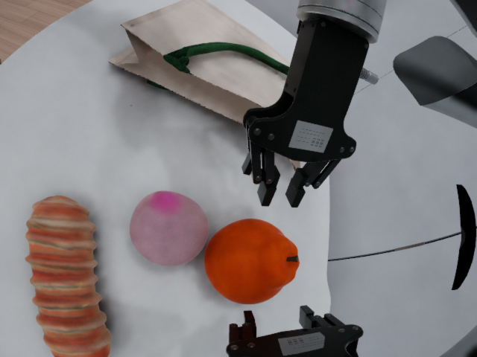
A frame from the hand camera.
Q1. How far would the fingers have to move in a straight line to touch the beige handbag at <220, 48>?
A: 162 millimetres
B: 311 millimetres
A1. B: 311 millimetres

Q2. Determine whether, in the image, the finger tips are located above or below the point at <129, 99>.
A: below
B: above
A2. A: below

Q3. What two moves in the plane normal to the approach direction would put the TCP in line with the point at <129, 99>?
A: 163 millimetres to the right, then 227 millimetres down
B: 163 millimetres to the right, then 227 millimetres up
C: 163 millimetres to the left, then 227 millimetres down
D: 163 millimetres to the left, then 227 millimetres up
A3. D: 163 millimetres to the left, then 227 millimetres up

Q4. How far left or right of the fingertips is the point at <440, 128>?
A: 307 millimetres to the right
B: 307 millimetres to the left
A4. A: 307 millimetres to the right

